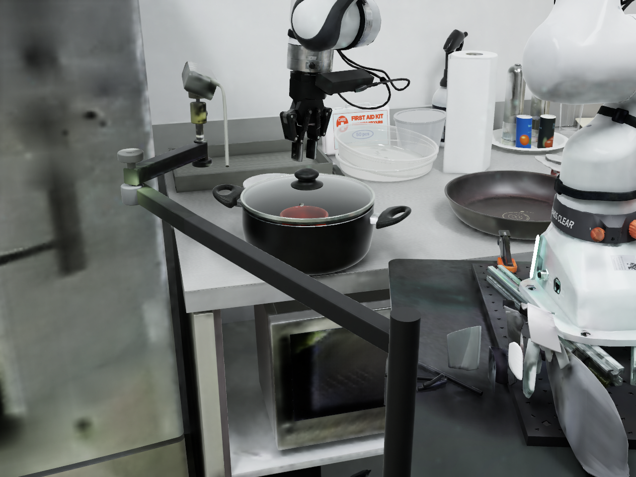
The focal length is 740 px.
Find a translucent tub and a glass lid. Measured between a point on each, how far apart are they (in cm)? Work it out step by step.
Translucent tub: pixel (407, 131), depth ≈ 194.6 cm
Glass lid: pixel (288, 204), depth ≈ 128.9 cm
Gap in the image plane ≈ 36.2 cm
Depth gap = 194.6 - 128.9 = 65.7 cm
Distance = √(gap in the image plane² + depth gap²) = √(36.2² + 65.7²) = 75.0 cm
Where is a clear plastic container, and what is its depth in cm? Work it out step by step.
Pixel: (390, 161)
Edge pixels: (338, 148), (436, 157)
Span in pixels = √((436 - 338)² + (157 - 148)²) = 98 px
True span ≈ 24.4 cm
Distance = focal length · true span / span in pixels = 740 · 24.4 / 98 = 184.2 cm
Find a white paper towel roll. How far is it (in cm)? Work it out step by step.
Pixel: (476, 108)
Edge pixels: (467, 173), (473, 50)
Span in pixels = √((473 - 467)² + (173 - 50)²) = 123 px
True span ≈ 30.1 cm
Distance = focal length · true span / span in pixels = 740 · 30.1 / 123 = 181.1 cm
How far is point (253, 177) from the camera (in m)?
1.62
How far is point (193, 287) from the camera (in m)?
1.28
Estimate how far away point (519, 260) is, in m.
1.42
